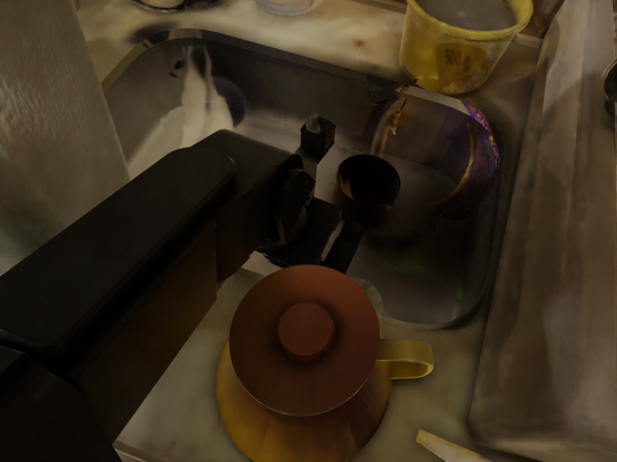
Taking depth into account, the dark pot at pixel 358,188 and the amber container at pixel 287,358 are 35 centimeters apart.
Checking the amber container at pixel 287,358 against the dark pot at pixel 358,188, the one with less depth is the amber container.
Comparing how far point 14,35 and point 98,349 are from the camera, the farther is point 14,35.
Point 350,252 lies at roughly 38 centimeters from the camera.
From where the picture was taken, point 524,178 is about 36 centimeters away.
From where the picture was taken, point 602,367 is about 20 centimeters away.
